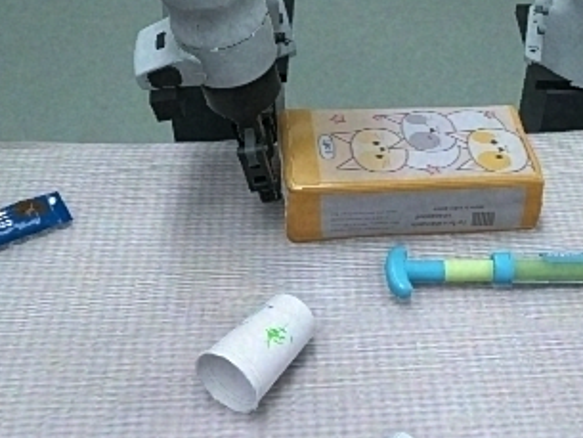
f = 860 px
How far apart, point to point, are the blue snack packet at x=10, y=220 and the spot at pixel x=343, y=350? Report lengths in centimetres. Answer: about 37.8 centimeters
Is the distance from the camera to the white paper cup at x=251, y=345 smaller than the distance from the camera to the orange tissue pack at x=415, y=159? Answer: yes
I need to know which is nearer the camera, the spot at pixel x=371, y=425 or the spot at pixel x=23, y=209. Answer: the spot at pixel x=371, y=425
